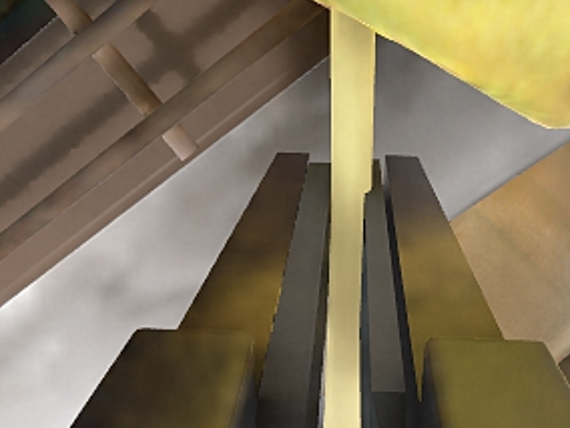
| depth reading for point column 229, row 308 (centimetres) | 4.5 |
| depth reading for point column 9, row 422 (centimetres) | 15.2 |
| depth reading for point column 554, row 286 (centimetres) | 30.4 |
| depth reading for point column 269, row 121 (centimetres) | 10.0 |
| depth reading for point column 257, row 264 (centimetres) | 5.1 |
| depth reading for point column 71, row 17 (centimetres) | 7.5 |
| point column 9, row 422–point column 71, row 17 distance (centimetres) | 11.1 |
| point column 55, row 177 observed depth (centimetres) | 9.6 |
